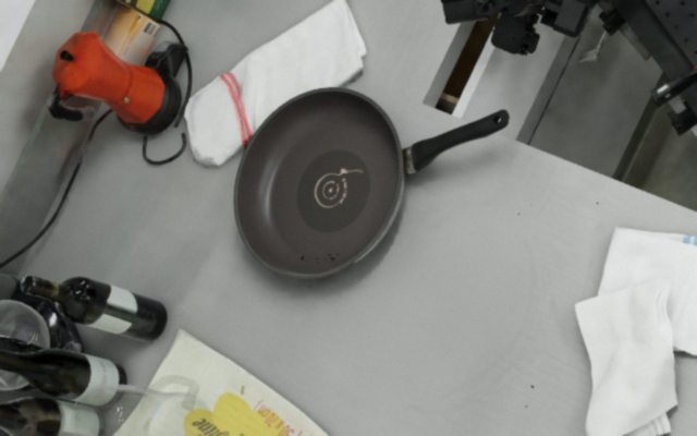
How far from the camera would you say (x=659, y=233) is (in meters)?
1.873

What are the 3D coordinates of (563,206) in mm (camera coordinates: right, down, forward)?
(312, -17, 1963)

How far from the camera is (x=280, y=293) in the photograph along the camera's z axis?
2178 millimetres

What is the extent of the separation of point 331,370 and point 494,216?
0.350 m

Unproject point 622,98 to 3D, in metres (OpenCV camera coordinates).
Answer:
(0.553, -0.241, 2.729)

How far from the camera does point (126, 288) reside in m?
2.345

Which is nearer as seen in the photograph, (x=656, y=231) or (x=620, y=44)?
(x=656, y=231)

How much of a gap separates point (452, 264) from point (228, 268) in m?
0.415

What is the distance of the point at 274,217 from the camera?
7.270 ft

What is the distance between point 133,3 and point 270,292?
59.8 cm

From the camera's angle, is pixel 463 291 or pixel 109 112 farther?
pixel 109 112

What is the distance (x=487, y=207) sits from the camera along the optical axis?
2.026m

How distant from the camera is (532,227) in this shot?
198.0 cm

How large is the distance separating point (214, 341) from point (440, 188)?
463 millimetres

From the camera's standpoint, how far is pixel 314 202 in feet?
7.165

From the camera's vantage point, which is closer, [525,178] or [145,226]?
[525,178]

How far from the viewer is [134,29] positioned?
7.916ft
